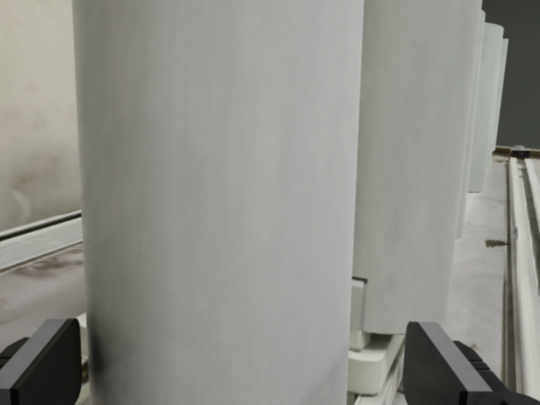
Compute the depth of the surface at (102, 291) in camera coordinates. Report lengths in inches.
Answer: 5.2 in
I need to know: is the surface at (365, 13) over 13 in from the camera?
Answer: nope
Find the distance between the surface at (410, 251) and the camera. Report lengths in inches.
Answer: 9.9 in
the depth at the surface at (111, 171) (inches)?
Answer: 4.9 in
